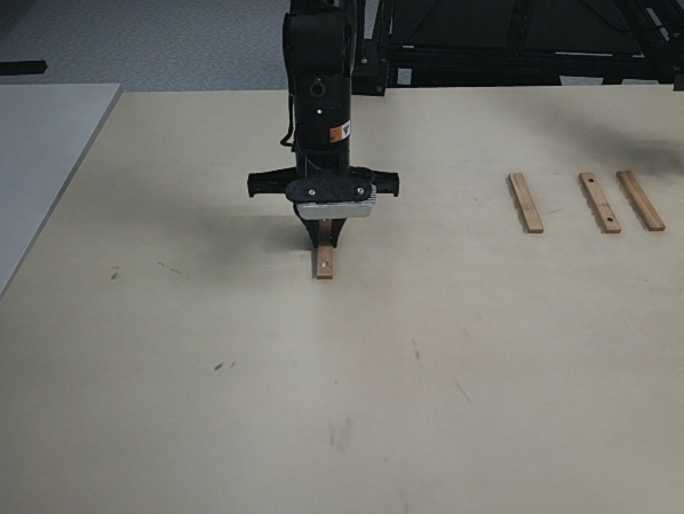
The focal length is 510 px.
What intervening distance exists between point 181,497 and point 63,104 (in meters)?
0.68

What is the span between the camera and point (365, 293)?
0.57 meters

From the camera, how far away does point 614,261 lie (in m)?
0.59

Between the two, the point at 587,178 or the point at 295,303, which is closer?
the point at 295,303

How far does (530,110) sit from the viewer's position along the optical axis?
2.658ft

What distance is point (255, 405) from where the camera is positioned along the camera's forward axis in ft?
1.57

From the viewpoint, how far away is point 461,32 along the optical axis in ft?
3.46

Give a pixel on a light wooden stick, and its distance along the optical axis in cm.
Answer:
(599,210), 64.2 cm

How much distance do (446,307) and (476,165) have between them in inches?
10.10

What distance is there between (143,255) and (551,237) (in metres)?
0.49

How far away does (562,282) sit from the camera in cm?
57.4

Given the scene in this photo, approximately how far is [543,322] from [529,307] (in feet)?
0.07

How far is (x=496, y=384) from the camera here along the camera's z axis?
49.0 centimetres

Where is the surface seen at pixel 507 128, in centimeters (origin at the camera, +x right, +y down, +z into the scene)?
(24.8, -19.3, 77.7)

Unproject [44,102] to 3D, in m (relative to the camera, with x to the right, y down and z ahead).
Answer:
(-0.487, -0.252, 0.837)

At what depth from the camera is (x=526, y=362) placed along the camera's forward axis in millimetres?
505

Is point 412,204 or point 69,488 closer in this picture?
point 69,488

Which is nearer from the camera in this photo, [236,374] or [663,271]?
[236,374]
